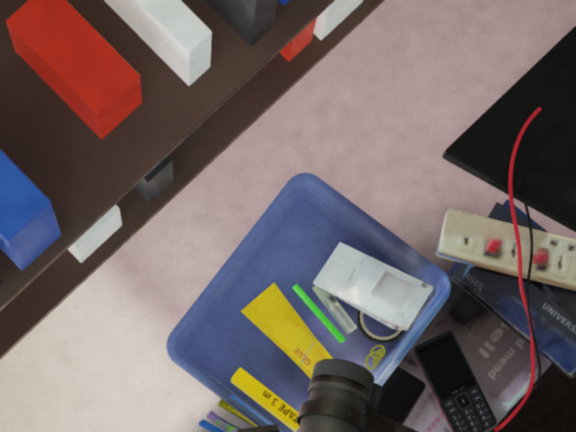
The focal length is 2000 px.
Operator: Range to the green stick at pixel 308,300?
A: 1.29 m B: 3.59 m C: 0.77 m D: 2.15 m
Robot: D
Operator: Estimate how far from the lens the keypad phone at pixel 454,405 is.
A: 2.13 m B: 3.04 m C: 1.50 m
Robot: A
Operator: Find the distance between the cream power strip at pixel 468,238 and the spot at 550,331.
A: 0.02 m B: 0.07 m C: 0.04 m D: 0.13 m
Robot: D
